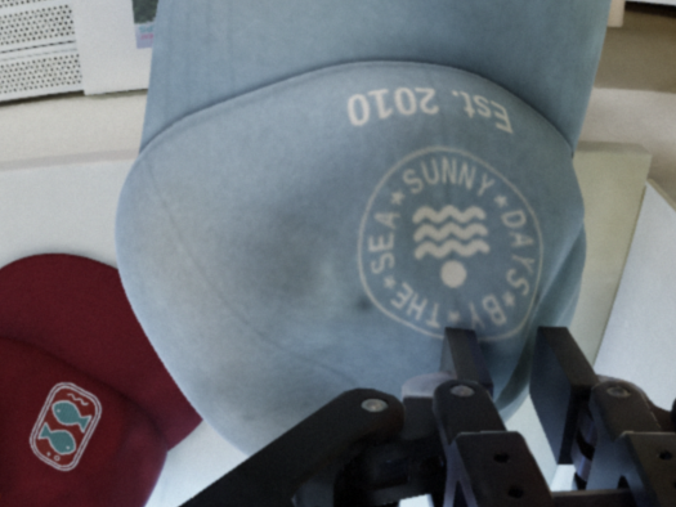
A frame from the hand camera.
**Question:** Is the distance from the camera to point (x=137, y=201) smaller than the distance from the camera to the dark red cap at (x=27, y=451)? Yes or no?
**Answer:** yes

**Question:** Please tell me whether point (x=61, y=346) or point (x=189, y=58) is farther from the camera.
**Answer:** point (x=61, y=346)

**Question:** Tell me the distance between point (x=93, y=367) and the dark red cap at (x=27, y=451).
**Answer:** 7.2cm

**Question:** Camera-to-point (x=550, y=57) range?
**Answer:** 18.5cm

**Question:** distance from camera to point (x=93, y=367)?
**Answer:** 37.7cm

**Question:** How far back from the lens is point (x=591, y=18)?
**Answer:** 18.6cm

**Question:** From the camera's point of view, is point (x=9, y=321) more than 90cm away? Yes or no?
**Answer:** no

